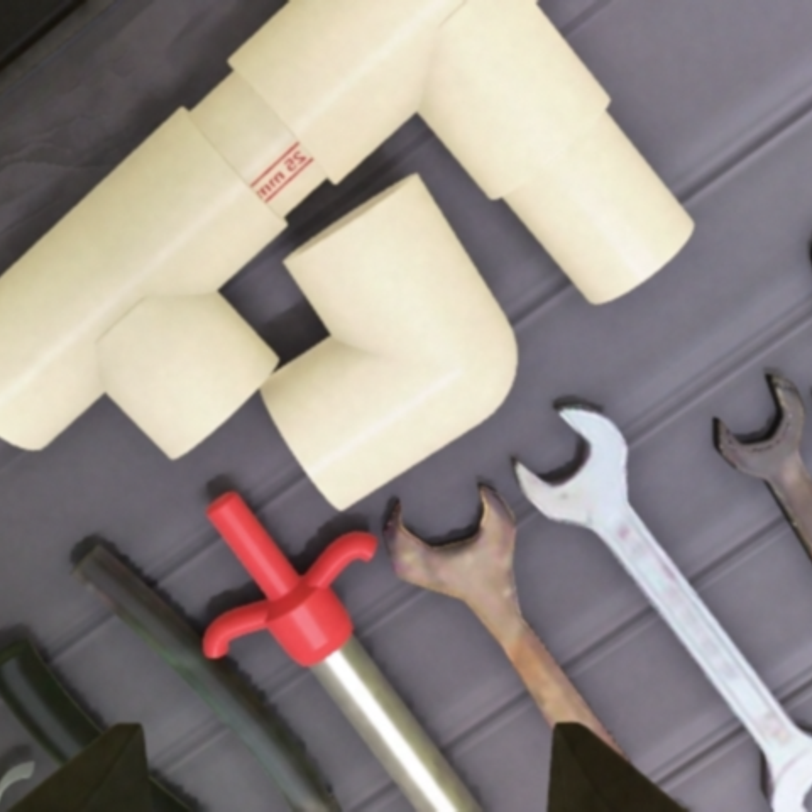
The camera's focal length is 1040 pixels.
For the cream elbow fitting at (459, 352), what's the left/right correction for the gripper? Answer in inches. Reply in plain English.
Seen from the wrist camera, the cream elbow fitting at (459, 352) is offset from the fingertips by 1.0 in right.
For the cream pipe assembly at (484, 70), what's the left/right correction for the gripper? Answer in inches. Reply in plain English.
Seen from the wrist camera, the cream pipe assembly at (484, 70) is offset from the fingertips by 1.1 in right.
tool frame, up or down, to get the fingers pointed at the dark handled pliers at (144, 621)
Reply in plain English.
For pointing at the dark handled pliers at (144, 621), the required vertical shift in the gripper's frame is down.
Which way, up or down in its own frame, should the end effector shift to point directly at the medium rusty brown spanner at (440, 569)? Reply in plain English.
To aim directly at the medium rusty brown spanner at (440, 569), the end effector must shift, in its own frame, down.
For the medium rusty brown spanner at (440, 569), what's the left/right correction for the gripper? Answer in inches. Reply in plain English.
Seen from the wrist camera, the medium rusty brown spanner at (440, 569) is offset from the fingertips by 1.0 in right.
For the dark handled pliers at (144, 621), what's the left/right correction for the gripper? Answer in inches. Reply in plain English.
Seen from the wrist camera, the dark handled pliers at (144, 621) is offset from the fingertips by 2.2 in left.
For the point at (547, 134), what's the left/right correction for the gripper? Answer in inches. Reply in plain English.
Seen from the wrist camera, the point at (547, 134) is offset from the fingertips by 1.7 in right.
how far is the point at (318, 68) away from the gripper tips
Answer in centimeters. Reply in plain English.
Distance from the claw tips to the point at (318, 68) is estimated at 16.0 cm.
